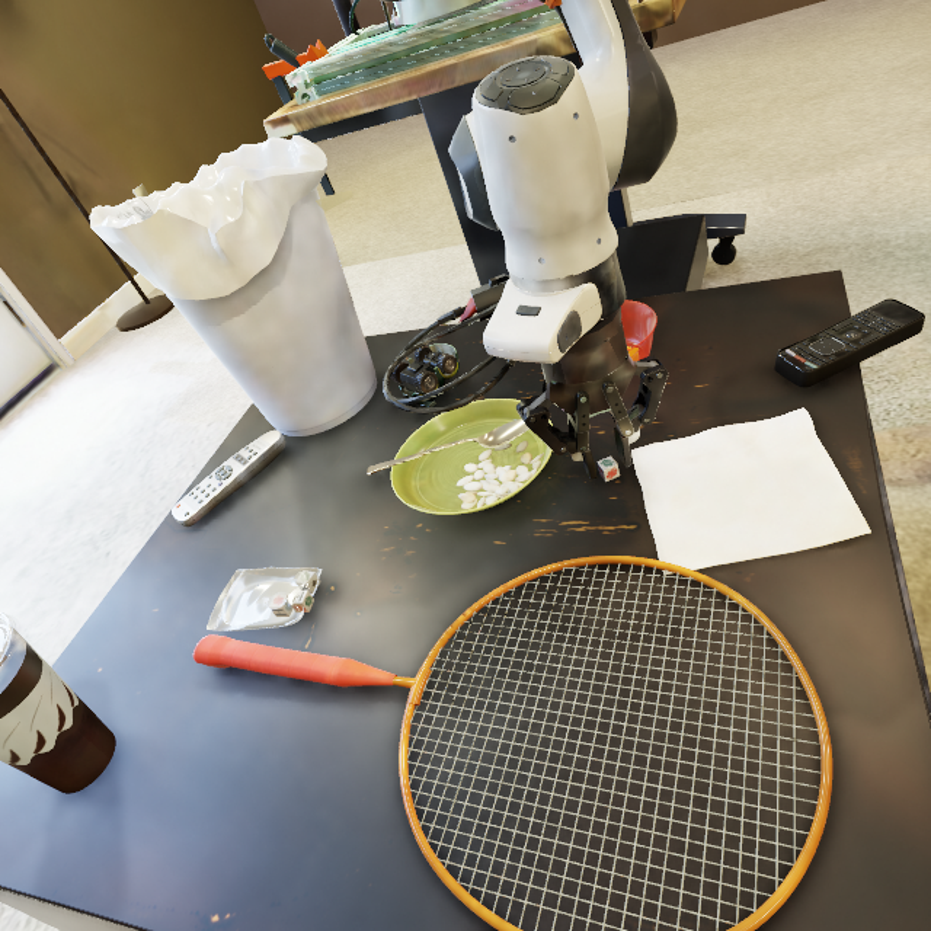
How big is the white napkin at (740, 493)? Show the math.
Actual size ~ 16.5 cm
Edge pixels: (647, 517), (836, 469)
Size in the image = sqrt((836 - 647)**2 + (517 - 469)**2) = 195 px
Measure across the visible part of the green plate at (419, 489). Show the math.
Actual size ~ 16.7 cm
Edge pixels: (397, 495), (549, 457)
Size in the image = sqrt((549 - 397)**2 + (495 - 457)**2) = 157 px
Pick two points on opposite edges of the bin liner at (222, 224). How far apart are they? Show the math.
Actual size ~ 22.2 cm
Edge pixels: (129, 264), (318, 184)
Size in the image = sqrt((318 - 129)**2 + (264 - 184)**2) = 205 px
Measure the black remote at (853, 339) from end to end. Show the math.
Actual size ~ 15.0 cm
Edge pixels: (780, 375), (917, 309)
Size in the image = sqrt((917 - 780)**2 + (375 - 309)**2) = 152 px
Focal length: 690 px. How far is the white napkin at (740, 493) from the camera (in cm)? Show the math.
Depth = focal length * actual size / size in the image = 690 * 16.5 / 195 = 58.4 cm
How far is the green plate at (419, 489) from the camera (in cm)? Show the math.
Depth = focal length * actual size / size in the image = 690 * 16.7 / 157 = 73.4 cm
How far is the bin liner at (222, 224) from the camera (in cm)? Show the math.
Depth = focal length * actual size / size in the image = 690 * 22.2 / 205 = 74.7 cm
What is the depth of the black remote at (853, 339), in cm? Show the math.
Depth = focal length * actual size / size in the image = 690 * 15.0 / 152 = 68.1 cm
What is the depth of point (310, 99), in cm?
104.7
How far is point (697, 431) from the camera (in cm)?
69.9
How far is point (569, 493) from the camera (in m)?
0.689
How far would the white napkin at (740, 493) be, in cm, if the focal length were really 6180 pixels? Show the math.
Depth = focal length * actual size / size in the image = 6180 * 16.5 / 195 = 522.9 cm
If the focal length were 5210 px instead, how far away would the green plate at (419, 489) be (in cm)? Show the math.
Depth = focal length * actual size / size in the image = 5210 * 16.7 / 157 = 554.2 cm
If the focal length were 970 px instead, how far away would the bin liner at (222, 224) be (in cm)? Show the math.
Depth = focal length * actual size / size in the image = 970 * 22.2 / 205 = 105.0 cm
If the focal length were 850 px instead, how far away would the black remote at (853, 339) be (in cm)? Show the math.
Depth = focal length * actual size / size in the image = 850 * 15.0 / 152 = 83.9 cm
